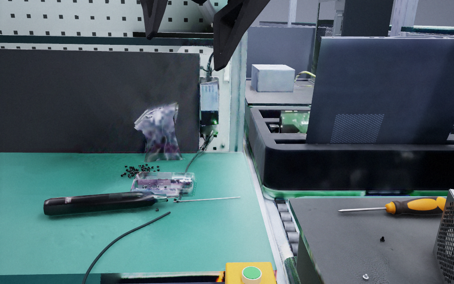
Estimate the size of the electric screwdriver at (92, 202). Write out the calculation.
Actual size ≈ 24.5 cm
Endpoints: (43, 207), (178, 195)
Apparent size = √((178 - 43)² + (207 - 195)²) = 136 px
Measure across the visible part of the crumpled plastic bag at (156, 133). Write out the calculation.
Actual size ≈ 12.6 cm
Endpoints: (154, 114), (160, 160)
Apparent size = √((160 - 154)² + (160 - 114)²) = 46 px
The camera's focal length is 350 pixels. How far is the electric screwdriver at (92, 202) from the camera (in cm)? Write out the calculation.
Distance = focal length × actual size / apparent size = 350 × 24.5 / 136 = 63.1 cm
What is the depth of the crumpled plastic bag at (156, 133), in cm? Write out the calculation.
Distance = focal length × actual size / apparent size = 350 × 12.6 / 46 = 95.9 cm
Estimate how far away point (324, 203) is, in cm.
53.2
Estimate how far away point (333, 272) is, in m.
0.385
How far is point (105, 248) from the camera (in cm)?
55.6
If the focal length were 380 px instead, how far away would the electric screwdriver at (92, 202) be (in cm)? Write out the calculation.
Distance = focal length × actual size / apparent size = 380 × 24.5 / 136 = 68.5 cm
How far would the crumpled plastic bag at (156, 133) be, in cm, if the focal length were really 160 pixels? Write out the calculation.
Distance = focal length × actual size / apparent size = 160 × 12.6 / 46 = 43.8 cm
